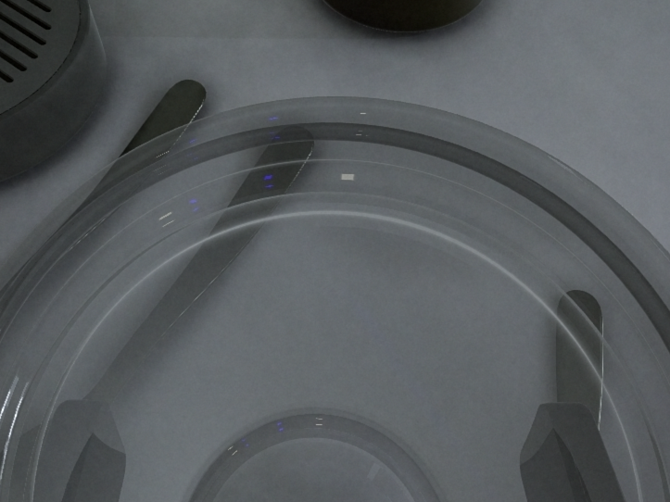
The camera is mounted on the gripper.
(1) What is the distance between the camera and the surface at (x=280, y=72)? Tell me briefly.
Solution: The z-distance from the camera to the surface at (x=280, y=72) is 0.268 m.
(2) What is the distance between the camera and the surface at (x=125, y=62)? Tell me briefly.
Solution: The z-distance from the camera to the surface at (x=125, y=62) is 0.267 m.
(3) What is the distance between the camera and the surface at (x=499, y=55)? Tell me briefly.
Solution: The z-distance from the camera to the surface at (x=499, y=55) is 0.279 m.
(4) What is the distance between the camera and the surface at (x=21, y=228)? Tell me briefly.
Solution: The z-distance from the camera to the surface at (x=21, y=228) is 0.225 m.
